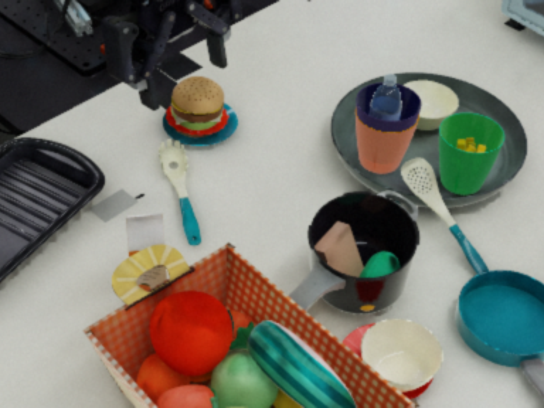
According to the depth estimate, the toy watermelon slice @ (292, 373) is 0.84 meters from the camera.
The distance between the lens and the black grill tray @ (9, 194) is 1.12 meters.
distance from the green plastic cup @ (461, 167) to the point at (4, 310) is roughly 0.54 meters
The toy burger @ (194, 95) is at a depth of 1.17 meters.
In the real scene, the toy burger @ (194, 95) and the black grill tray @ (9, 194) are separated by 0.26 meters, point to point.
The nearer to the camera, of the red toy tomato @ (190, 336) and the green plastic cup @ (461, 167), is the red toy tomato.
